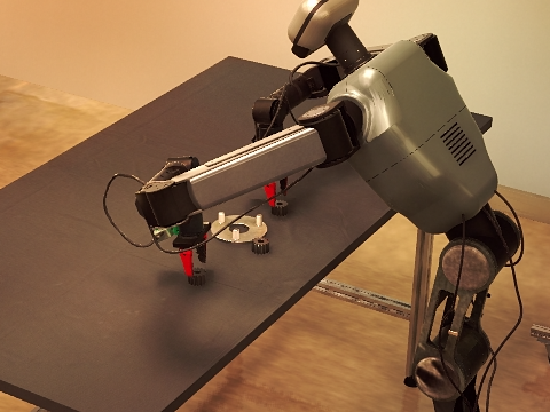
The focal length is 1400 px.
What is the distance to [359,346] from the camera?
4591 mm

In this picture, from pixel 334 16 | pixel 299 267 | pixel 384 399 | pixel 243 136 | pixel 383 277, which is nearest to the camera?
pixel 334 16

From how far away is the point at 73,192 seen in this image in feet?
11.626

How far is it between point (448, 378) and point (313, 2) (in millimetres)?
883

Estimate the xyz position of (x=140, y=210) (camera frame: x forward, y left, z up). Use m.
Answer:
(2.838, 0.274, -0.008)

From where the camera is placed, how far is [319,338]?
4.627 meters

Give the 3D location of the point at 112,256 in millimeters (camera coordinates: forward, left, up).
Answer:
(3255, 378, -119)

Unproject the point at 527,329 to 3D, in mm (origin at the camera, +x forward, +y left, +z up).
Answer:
(4716, -851, -415)

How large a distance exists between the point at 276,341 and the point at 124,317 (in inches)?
64.16

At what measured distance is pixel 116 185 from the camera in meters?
3.585

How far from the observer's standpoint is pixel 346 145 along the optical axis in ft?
9.244

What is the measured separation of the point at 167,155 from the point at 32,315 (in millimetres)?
865

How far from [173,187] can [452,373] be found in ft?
2.655

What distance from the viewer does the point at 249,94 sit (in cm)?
415.2

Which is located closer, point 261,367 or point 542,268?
point 261,367

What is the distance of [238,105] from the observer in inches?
160.34

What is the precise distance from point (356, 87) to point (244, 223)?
0.630 meters

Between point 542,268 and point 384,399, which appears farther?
point 542,268

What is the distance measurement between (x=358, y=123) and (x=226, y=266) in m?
0.555

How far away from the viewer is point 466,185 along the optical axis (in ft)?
9.623

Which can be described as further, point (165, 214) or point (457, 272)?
point (457, 272)

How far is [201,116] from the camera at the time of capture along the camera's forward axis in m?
3.998

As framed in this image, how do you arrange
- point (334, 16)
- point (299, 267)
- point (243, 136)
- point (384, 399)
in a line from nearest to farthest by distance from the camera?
point (334, 16)
point (299, 267)
point (243, 136)
point (384, 399)
